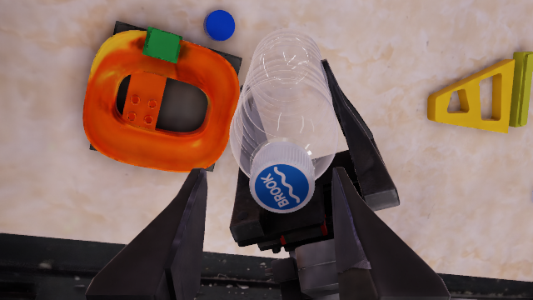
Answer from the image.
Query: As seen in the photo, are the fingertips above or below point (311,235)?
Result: Above.
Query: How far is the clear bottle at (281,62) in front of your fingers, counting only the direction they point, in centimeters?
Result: Approx. 9.0 centimeters.
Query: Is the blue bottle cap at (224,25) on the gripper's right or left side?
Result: Left.
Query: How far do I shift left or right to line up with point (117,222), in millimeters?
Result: Left 158 millimeters.
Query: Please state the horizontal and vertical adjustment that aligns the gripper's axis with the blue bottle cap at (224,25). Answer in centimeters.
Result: Left 4.2 centimeters and up 3.5 centimeters.
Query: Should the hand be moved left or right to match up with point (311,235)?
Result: Right.
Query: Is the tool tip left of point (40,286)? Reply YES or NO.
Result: NO.
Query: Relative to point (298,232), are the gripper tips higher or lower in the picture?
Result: Higher.
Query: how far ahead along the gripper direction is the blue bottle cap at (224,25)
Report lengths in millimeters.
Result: Approx. 253 millimeters.
